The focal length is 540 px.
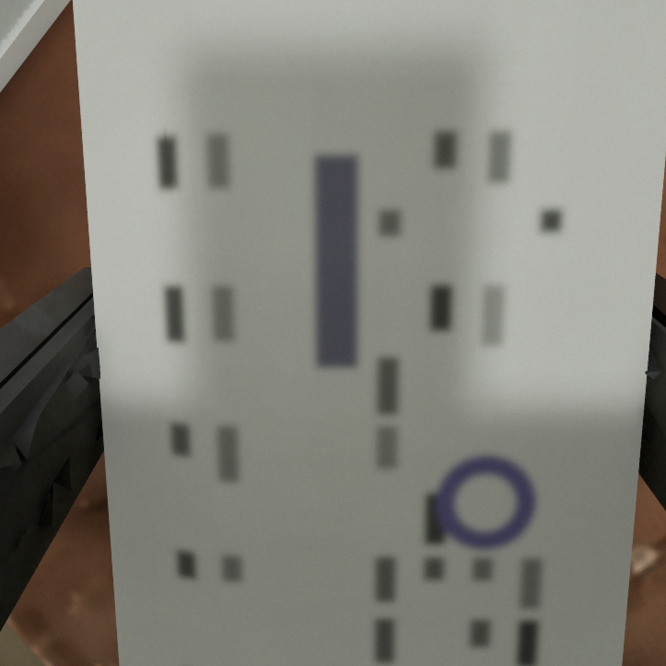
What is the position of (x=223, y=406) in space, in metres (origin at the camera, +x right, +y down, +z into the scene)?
(-0.011, 0.007, 0.054)

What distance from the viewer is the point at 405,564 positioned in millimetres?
56

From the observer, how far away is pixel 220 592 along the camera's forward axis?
5.7cm

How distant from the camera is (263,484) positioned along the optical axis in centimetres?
5.5

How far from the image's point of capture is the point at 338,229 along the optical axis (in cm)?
5.1

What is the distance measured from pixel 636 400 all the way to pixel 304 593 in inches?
1.53

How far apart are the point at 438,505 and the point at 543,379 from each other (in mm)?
16

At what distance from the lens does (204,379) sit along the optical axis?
2.11 inches

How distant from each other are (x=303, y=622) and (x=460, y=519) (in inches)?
0.78

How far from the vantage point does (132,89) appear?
5.1cm

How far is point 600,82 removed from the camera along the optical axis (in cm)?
4.9

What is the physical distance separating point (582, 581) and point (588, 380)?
0.021m

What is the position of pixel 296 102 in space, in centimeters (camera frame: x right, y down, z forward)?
(-0.3, -2.1, 5.0)

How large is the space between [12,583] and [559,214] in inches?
2.23

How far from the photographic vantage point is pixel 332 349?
0.174 feet

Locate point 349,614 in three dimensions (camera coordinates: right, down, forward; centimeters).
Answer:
(0.2, 3.0, 5.7)

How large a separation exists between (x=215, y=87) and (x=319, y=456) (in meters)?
0.036

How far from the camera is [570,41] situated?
0.160ft
